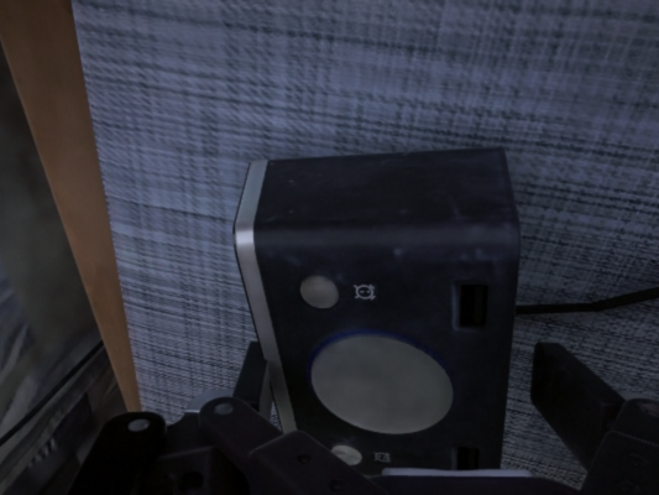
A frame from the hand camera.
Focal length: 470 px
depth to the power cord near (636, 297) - 166 mm
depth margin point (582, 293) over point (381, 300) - 62 mm
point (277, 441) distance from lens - 93 mm
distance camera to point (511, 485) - 92 mm
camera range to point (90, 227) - 216 mm
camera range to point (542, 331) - 194 mm
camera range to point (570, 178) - 159 mm
